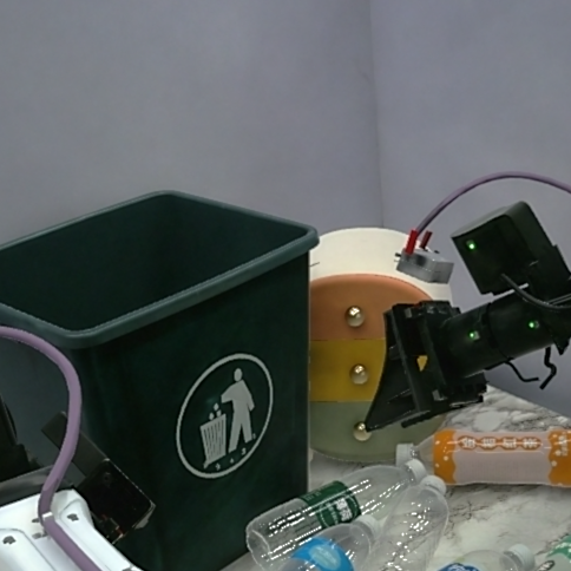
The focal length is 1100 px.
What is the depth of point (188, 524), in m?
1.129
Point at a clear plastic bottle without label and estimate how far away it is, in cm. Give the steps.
Pixel: (415, 516)
Opposite edges: (378, 538), (429, 564)
Span in pixels = √((429 − 378)² + (564 − 538)²) = 57 px
Physical span ≈ 5.9 cm
Depth = focal length × physical span ÷ span in pixels = 1100 × 5.9 ÷ 57 = 113.9 cm
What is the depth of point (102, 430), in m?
1.012
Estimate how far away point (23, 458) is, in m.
0.688
